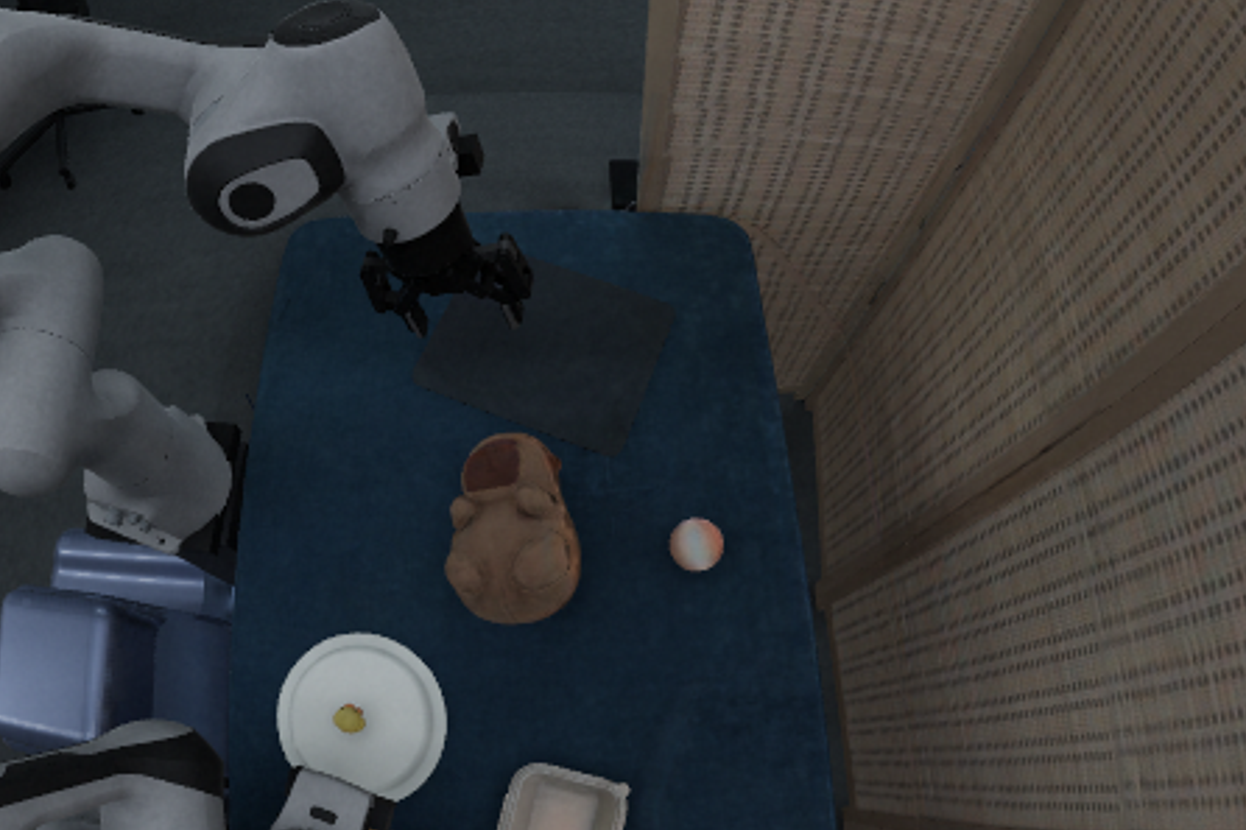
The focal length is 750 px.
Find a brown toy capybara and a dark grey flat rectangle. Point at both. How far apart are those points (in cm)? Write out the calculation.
Brown toy capybara: pixel (504, 523), depth: about 74.7 cm
Dark grey flat rectangle: pixel (467, 359), depth: about 95.8 cm
Difference in the image plane: about 19.8 cm
Depth difference = 95.8 - 74.7 = 21.1 cm
Distance = sqrt(difference in the image plane^2 + depth difference^2) = sqrt(19.8^2 + 21.1^2) = 28.9 cm
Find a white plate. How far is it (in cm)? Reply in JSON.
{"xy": [412, 694], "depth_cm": 75.2}
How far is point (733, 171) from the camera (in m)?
1.07
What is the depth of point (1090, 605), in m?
0.71
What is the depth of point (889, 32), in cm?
83.2
